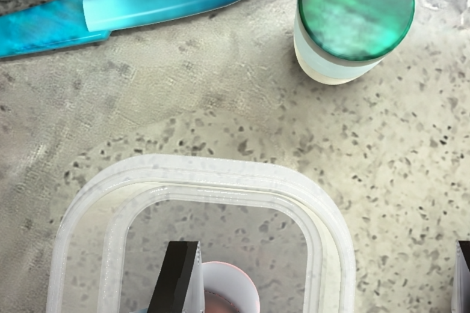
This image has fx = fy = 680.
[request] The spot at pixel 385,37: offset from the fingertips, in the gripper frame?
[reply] Using the gripper's own axes, the move from the fingertips to the spot at pixel 385,37 is 2.2 centimetres to the right, 3.7 centimetres up and 8.5 centimetres forward.
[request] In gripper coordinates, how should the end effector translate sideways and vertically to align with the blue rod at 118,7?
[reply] Move 9.7 centimetres to the left and 2.7 centimetres up.
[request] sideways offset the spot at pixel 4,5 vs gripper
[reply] 15.8 centimetres to the left or so.
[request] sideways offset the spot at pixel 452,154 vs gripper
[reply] 7.1 centimetres to the right or so.
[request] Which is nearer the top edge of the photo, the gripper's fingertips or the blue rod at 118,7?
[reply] The blue rod at 118,7 is nearer the top of the photo than the gripper's fingertips.
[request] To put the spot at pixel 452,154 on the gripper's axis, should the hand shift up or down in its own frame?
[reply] For pointing at the spot at pixel 452,154, the required vertical shift in the gripper's own frame is down.
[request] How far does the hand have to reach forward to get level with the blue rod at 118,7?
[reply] Looks like 18.6 centimetres.
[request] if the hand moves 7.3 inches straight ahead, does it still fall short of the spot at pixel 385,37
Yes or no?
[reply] no
